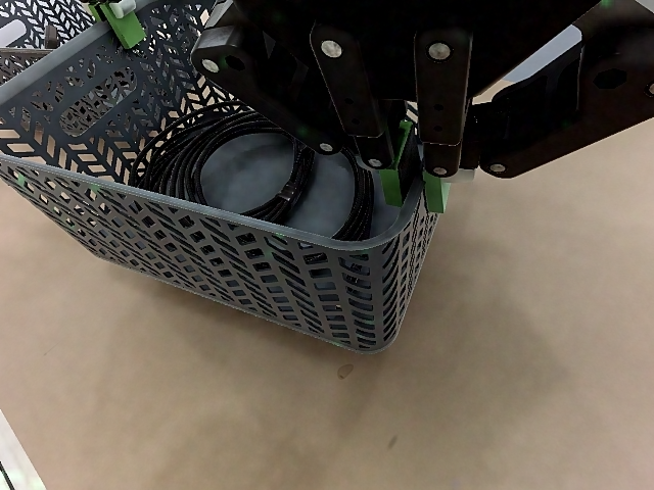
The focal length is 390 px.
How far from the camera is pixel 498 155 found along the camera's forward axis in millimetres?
119

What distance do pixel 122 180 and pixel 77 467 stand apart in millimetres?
237

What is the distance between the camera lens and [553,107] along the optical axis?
0.342ft

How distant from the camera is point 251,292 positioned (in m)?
0.240

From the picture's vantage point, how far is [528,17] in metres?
0.078

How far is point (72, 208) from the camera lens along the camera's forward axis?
0.829ft

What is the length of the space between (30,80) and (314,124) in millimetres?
268

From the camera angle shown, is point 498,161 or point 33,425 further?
point 33,425

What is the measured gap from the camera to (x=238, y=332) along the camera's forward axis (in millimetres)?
328

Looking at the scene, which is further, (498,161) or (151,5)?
(151,5)

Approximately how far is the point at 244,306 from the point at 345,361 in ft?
0.296

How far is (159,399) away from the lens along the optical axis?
0.992 feet

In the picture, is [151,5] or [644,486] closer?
[644,486]

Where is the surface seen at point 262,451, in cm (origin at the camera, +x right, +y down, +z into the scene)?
(-4.5, 14.3, 26.9)

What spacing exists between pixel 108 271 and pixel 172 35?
0.785 ft

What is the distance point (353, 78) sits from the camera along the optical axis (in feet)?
0.324

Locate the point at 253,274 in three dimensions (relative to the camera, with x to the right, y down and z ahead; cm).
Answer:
(-4.0, 1.6, 21.2)
